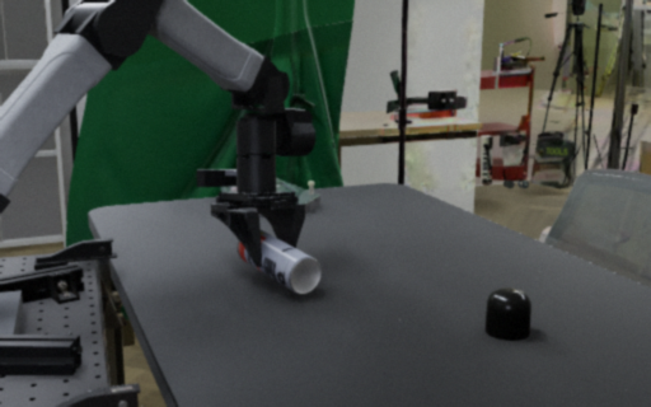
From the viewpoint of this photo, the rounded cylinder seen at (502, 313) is 91 cm away.
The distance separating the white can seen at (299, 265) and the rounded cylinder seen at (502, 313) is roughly 28 cm.
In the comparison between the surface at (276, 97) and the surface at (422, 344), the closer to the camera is the surface at (422, 344).
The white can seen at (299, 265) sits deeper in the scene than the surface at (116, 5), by 14 cm.
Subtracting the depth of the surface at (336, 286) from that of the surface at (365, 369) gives -25 cm.
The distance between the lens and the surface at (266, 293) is 107 cm.
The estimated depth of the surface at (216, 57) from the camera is 102 cm.
